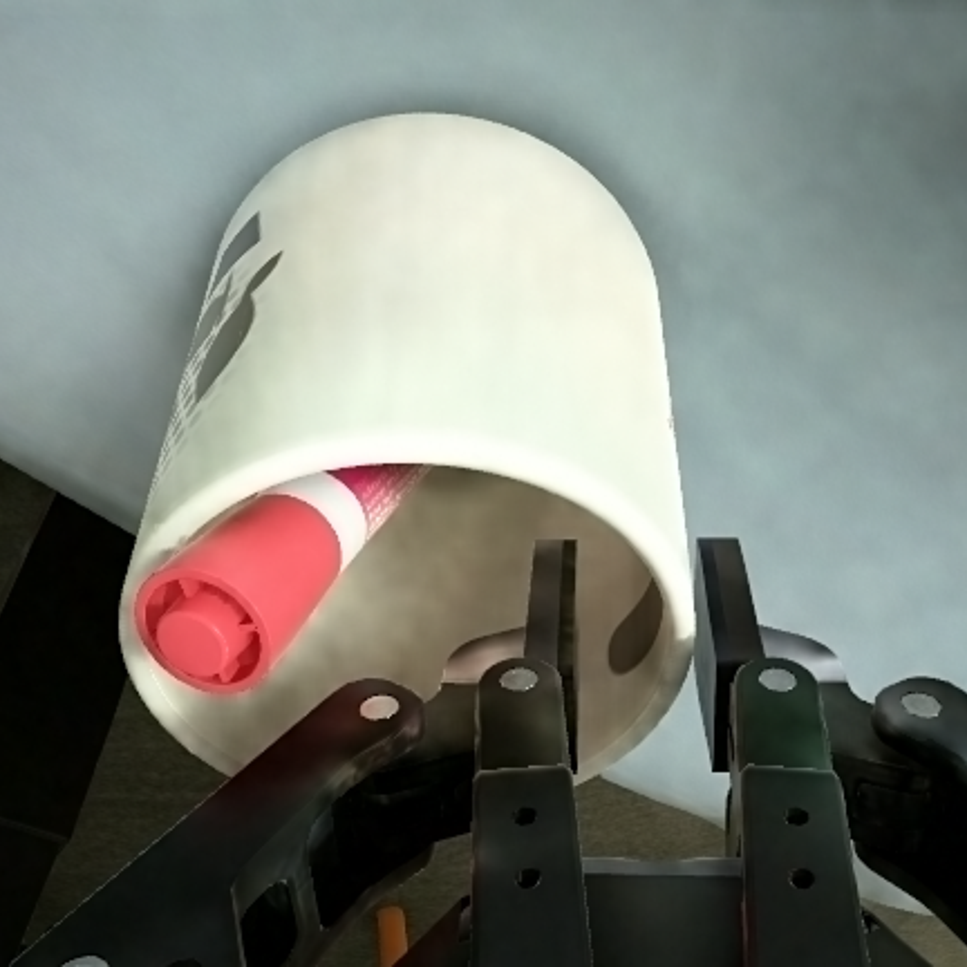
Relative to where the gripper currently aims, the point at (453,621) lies 0.04 m to the left and 0.03 m down.
